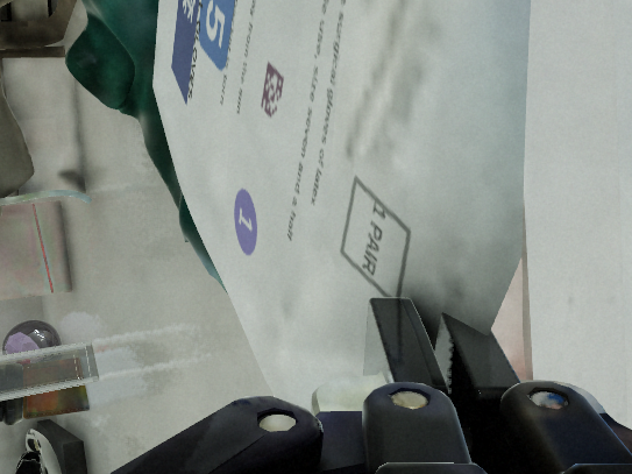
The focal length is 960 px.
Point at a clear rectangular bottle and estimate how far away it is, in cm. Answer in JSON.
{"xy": [20, 370], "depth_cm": 69.7}
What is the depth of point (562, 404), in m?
0.125
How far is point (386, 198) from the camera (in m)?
0.165
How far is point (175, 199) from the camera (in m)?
0.482
